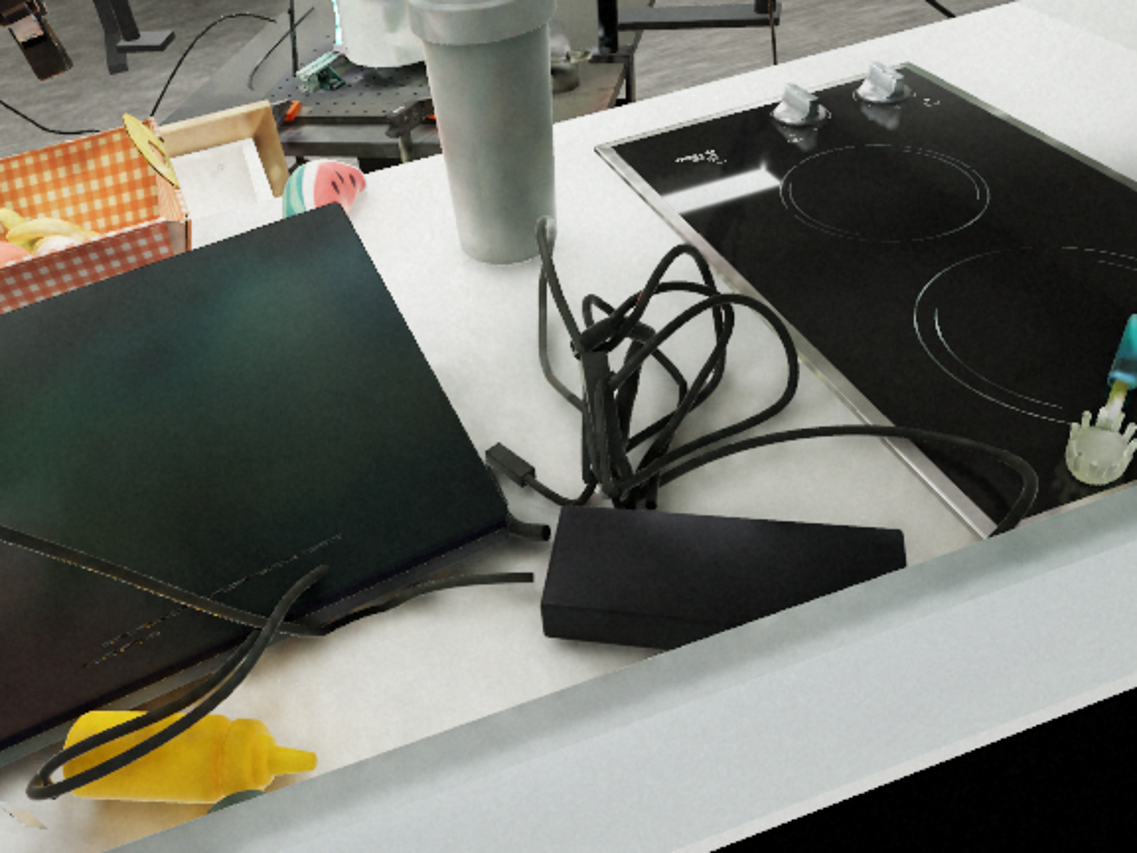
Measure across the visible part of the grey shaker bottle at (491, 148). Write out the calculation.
Physical span ≈ 7.6 cm
Opposite edges: (442, 155), (552, 140)
Span in the image = √((552 - 442)² + (155 - 140)²) = 111 px
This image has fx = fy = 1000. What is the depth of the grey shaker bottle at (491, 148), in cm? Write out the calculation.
Distance from the camera = focal length · physical span / span in the image = 1000 · 7.6 / 111 = 68.5 cm
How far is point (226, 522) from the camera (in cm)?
50.9
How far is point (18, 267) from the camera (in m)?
0.63
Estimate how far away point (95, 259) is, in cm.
64.3
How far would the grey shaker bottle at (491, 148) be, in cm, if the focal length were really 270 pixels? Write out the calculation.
Distance from the camera = focal length · physical span / span in the image = 270 · 7.6 / 111 = 18.5 cm
